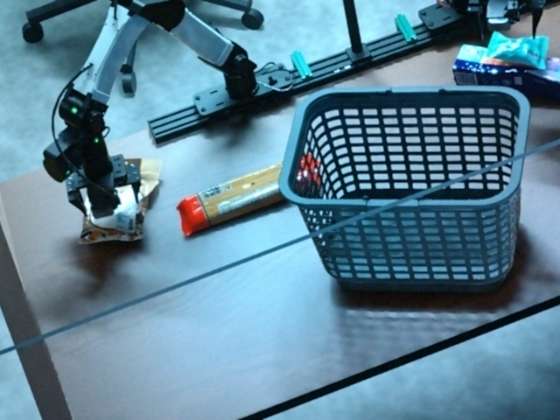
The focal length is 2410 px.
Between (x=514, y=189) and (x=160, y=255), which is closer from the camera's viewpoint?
(x=514, y=189)

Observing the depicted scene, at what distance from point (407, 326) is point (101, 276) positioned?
625 mm

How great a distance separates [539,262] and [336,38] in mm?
1776

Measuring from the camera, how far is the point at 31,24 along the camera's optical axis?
627.4 centimetres

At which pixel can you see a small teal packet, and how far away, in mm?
(511, 48), 4741 mm

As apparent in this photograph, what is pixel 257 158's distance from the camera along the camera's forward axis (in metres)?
4.797

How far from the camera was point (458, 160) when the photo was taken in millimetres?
4529

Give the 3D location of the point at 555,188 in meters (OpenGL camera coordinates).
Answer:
(0.524, 0.041, -4.598)

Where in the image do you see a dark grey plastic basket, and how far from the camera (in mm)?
(467, 94), 4423 mm

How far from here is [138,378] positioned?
14.576 feet

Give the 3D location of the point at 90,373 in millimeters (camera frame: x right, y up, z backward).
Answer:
(-351, -303, -4473)

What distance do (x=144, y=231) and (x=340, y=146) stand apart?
0.440m

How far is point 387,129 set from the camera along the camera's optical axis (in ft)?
15.723

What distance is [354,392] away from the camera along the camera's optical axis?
530.5 cm

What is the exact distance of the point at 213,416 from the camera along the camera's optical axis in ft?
14.266

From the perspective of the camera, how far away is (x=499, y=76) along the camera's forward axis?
188.11 inches

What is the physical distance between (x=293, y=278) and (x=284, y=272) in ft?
0.082

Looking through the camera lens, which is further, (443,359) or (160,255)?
(443,359)

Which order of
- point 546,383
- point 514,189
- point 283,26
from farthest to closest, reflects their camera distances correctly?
point 283,26, point 546,383, point 514,189
